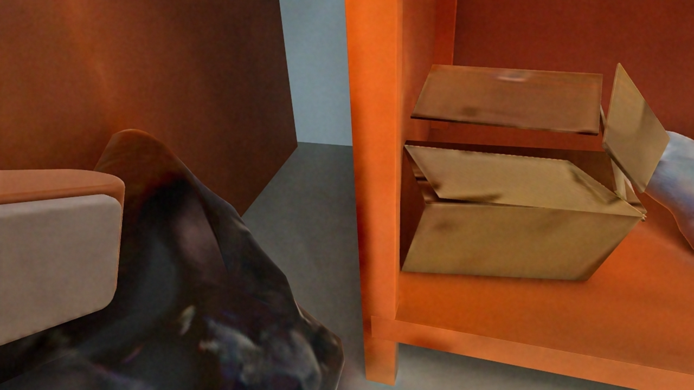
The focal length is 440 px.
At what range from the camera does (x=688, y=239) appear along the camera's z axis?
65.5cm

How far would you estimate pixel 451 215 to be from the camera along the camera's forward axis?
0.56 m

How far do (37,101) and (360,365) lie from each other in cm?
58.2

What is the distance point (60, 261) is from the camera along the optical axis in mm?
74

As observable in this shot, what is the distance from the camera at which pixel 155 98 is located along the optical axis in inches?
28.87

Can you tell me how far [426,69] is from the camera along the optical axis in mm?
869

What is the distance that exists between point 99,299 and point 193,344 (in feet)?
1.34

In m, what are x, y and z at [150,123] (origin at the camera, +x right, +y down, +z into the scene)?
(-0.327, -0.119, 0.728)

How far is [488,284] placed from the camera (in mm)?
629

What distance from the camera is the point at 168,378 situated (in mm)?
428

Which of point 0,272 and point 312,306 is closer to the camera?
point 0,272

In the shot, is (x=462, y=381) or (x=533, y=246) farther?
(x=462, y=381)

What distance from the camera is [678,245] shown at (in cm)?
67.4

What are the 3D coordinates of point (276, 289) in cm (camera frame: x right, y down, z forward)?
(-8.9, 12.0, 55.4)

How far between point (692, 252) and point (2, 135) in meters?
0.94

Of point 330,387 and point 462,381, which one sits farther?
point 462,381

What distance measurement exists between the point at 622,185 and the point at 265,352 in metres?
0.48
